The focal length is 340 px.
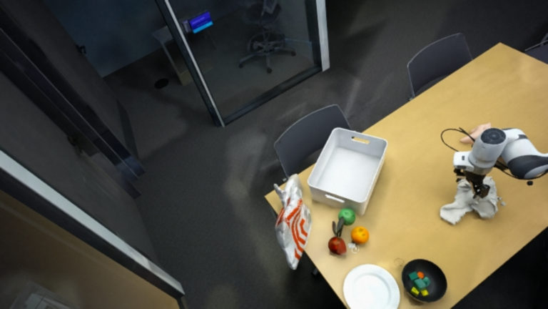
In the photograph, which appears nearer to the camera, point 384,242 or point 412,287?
point 412,287

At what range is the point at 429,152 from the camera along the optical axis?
5.837ft

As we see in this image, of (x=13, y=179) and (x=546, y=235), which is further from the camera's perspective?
(x=546, y=235)

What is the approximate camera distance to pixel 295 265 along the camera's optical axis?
4.995 feet

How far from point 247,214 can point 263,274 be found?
1.784 ft

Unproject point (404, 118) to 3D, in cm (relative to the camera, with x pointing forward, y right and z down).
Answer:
(194.4, 75.9, -20.9)

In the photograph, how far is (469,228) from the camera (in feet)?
4.950

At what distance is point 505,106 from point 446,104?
0.299 meters

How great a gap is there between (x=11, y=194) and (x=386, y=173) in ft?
5.516

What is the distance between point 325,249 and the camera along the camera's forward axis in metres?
1.572

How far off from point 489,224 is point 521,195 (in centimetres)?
22.9

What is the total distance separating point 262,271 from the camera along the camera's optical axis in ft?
8.464

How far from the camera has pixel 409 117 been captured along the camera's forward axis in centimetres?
194.1

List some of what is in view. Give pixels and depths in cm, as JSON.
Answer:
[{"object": "black bowl", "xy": [439, 278], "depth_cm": 138.4}, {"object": "chair", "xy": [449, 54], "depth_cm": 212.8}, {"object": "red produce", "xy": [334, 242], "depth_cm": 150.8}, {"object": "white storage box", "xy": [347, 157], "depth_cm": 185.3}]

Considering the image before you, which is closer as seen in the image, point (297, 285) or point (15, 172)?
point (15, 172)

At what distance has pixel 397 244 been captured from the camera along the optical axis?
1.525 meters

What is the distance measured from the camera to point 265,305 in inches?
95.59

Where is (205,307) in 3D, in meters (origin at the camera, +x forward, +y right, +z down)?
(2.500, -0.513, 1.136)
